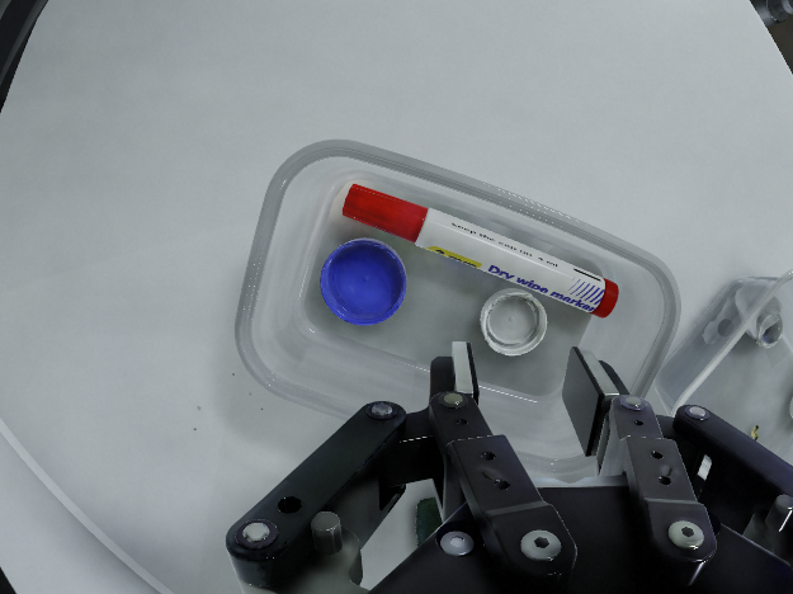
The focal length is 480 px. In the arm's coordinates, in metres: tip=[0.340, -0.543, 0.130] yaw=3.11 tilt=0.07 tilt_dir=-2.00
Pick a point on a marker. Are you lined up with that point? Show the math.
Marker: pixel (566, 278)
Where the gripper would land: (492, 312)
Error right in the image ≈ 0.031 m
Error up in the image ≈ 0.022 m
Image right, in the arm's axes = (cos(yaw), sin(yaw)) = (cos(3.11), sin(3.11)) = (-1.000, 0.032)
Image up, in the arm's axes = (-sin(yaw), cos(yaw)) = (-0.032, -1.000)
Move = error right × image right + error up × image up = 0.031 × (-1.000, 0.032) + 0.022 × (-0.032, -1.000) = (-0.032, -0.021) m
Goal = tip + move = (0.340, -0.543) + (-0.032, -0.021) = (0.308, -0.564) m
Distance to move = √((-0.032)² + (-0.021)²) = 0.038 m
Lined up (within 0.02 m)? 0.038 ≥ 0.02, so no
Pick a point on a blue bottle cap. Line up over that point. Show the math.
Blue bottle cap: pixel (368, 265)
Where the gripper would land: (492, 312)
Error right in the image ≈ -0.061 m
Error up in the image ≈ 0.021 m
Image right, in the arm's axes = (cos(yaw), sin(yaw)) = (cos(3.11), sin(3.11)) = (-1.000, 0.032)
Image up, in the arm's axes = (-sin(yaw), cos(yaw)) = (-0.032, -1.000)
Move = error right × image right + error up × image up = -0.061 × (-1.000, 0.032) + 0.021 × (-0.032, -1.000) = (0.060, -0.023) m
Goal = tip + move = (0.340, -0.543) + (0.060, -0.023) = (0.400, -0.566) m
Distance to move = √(0.060² + (-0.023)²) = 0.064 m
Lined up before the move (within 0.02 m)? 0.064 ≥ 0.02, so no
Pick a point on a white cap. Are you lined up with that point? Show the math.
White cap: pixel (525, 320)
Where the gripper would land: (492, 312)
Error right in the image ≈ 0.017 m
Error up in the image ≈ -0.003 m
Image right, in the arm's axes = (cos(yaw), sin(yaw)) = (cos(3.11), sin(3.11)) = (-1.000, 0.032)
Image up, in the arm's axes = (-sin(yaw), cos(yaw)) = (-0.032, -1.000)
Move = error right × image right + error up × image up = 0.017 × (-1.000, 0.032) + (-0.003) × (-0.032, -1.000) = (-0.017, 0.004) m
Goal = tip + move = (0.340, -0.543) + (-0.017, 0.004) = (0.323, -0.539) m
Distance to move = √((-0.017)² + 0.004²) = 0.017 m
Lined up (within 0.02 m)? 0.017 < 0.02, so yes
